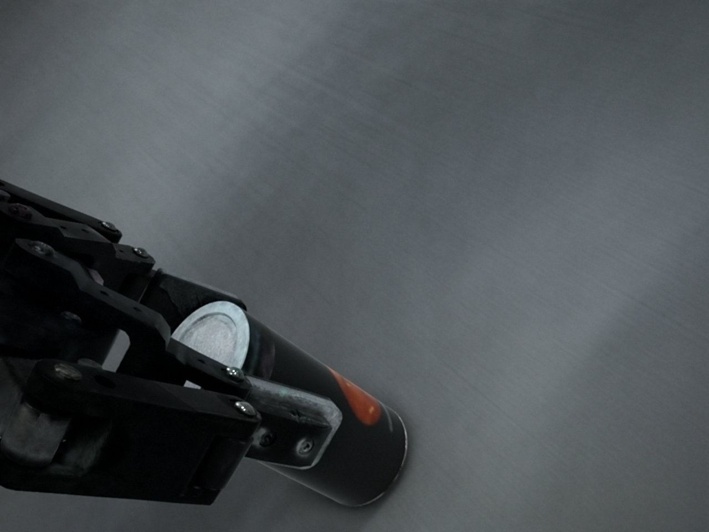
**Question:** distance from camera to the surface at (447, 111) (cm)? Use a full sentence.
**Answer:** The estimated depth of the surface at (447, 111) from the camera is 39.7 centimetres.

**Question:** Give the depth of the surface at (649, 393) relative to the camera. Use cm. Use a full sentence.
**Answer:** Along the camera's viewing axis, the surface at (649, 393) is 26.8 centimetres out.

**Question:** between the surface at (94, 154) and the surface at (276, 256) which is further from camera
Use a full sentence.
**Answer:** Between the surface at (94, 154) and the surface at (276, 256), the greater distance from the camera belongs to the surface at (94, 154).

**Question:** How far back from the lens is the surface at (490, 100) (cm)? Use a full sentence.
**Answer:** The surface at (490, 100) has a depth from the camera of 38.3 centimetres.

